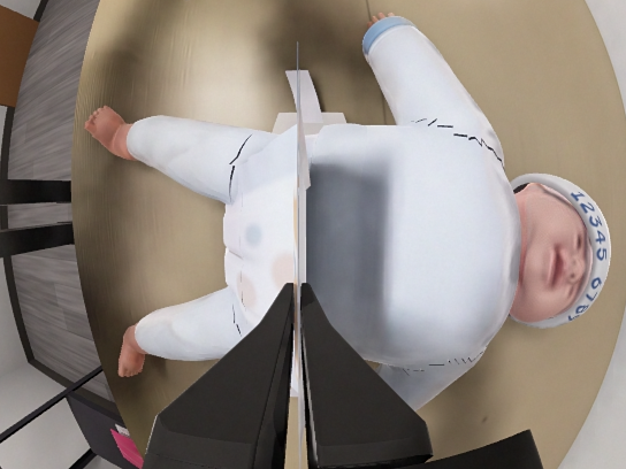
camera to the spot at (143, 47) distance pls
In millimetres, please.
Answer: 254 mm
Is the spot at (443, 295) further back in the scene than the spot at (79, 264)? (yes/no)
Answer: no
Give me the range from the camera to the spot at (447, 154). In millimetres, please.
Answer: 148 mm
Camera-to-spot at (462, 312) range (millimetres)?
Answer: 144 mm
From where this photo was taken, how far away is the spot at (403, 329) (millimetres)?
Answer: 153 mm
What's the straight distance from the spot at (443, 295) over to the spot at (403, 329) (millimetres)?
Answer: 31 mm
